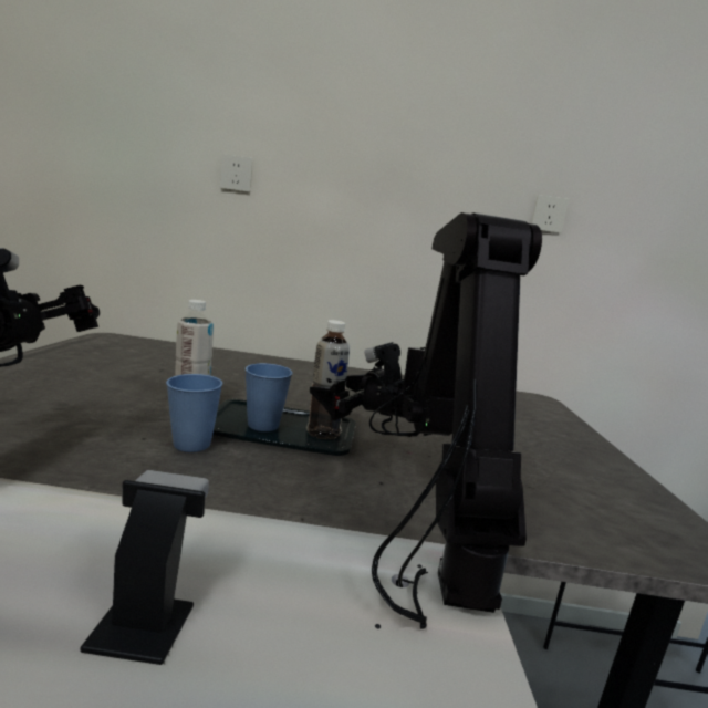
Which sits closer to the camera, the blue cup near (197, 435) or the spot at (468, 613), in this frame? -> The spot at (468, 613).
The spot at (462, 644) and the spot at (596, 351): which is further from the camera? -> The spot at (596, 351).
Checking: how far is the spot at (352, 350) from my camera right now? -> 127.8 centimetres.
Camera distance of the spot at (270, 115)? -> 115.6 centimetres.
